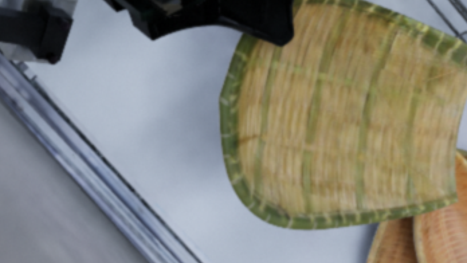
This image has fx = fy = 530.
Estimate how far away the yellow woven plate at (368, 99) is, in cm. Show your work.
Real size ≈ 16.7 cm
Opposite edges: (323, 229), (366, 1)
Size in the image = √((366 − 323)² + (229 − 1)²) = 232 px
Depth = focal length × real size / size in the image = 530 × 16.7 / 232 = 38.2 cm
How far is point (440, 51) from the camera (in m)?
0.414
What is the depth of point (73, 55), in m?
0.493
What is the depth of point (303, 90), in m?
0.395
